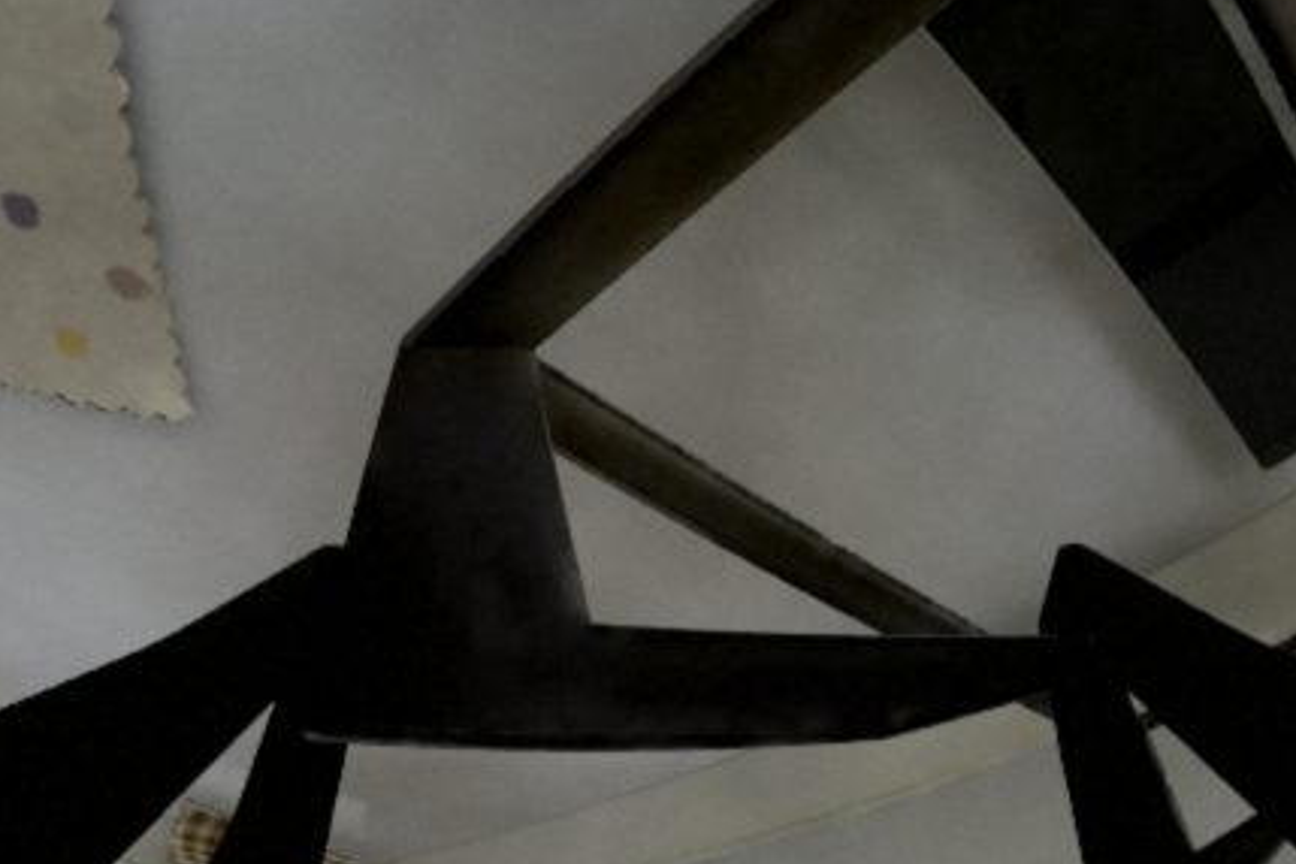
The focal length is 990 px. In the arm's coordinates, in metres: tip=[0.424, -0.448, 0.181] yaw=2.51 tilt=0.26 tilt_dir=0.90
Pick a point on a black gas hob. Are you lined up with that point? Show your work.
Black gas hob: pixel (1095, 34)
Going straight down, the gripper lands at: (703, 80)
Offset right in the picture ~ 0.080 m
Offset up in the picture ~ 0.020 m
Picture right, in the arm's axes = (cos(yaw), sin(yaw)) = (cos(2.51), sin(2.51)) = (-0.807, 0.590)
Picture up, in the arm's axes = (-sin(yaw), cos(yaw)) = (-0.590, -0.807)
Move = offset right * picture right + offset up * picture up = 0.080 * (-0.807, 0.590) + 0.020 * (-0.590, -0.807) = (-0.076, 0.031) m
New position = tip + move = (0.424, -0.448) + (-0.076, 0.031) = (0.348, -0.417) m
Length of the move = sqrt((-0.076)**2 + 0.031**2) = 0.082 m
Lined up (within 0.02 m)? 0.082 >= 0.02, so no
